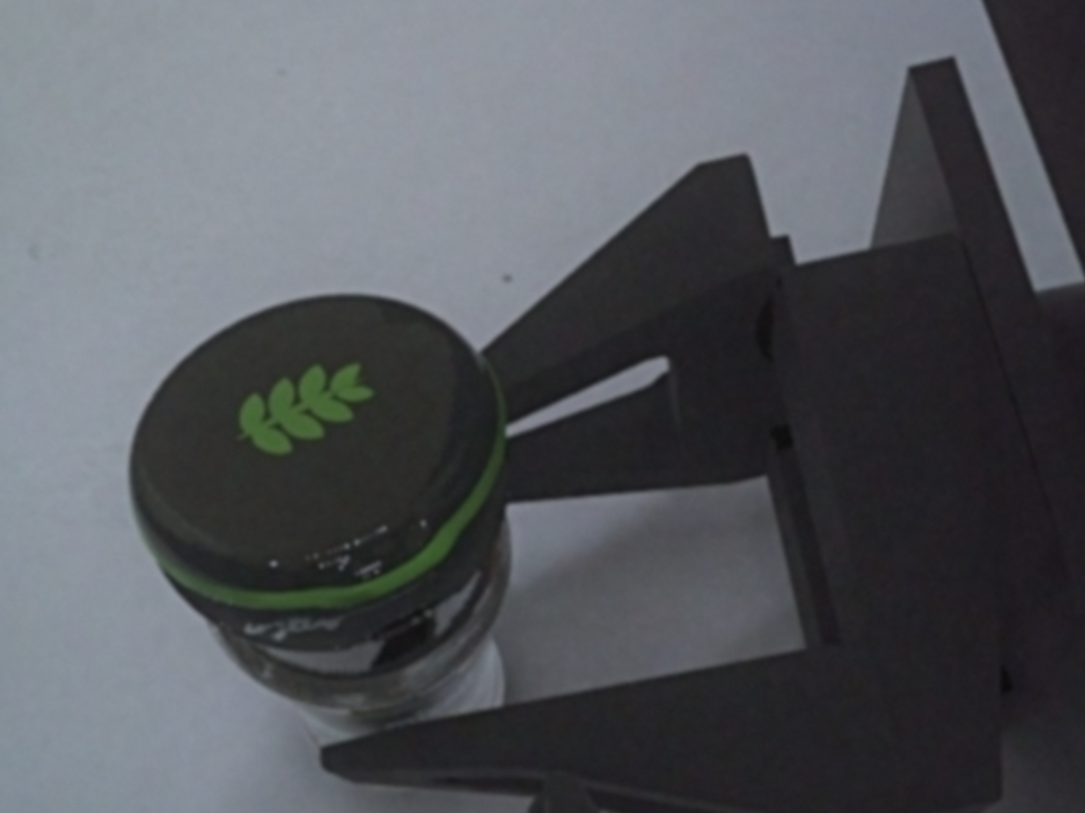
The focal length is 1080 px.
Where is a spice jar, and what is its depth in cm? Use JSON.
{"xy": [380, 548], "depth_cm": 10.1}
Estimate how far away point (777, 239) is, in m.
0.158
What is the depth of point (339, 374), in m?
0.112
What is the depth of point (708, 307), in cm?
14.0
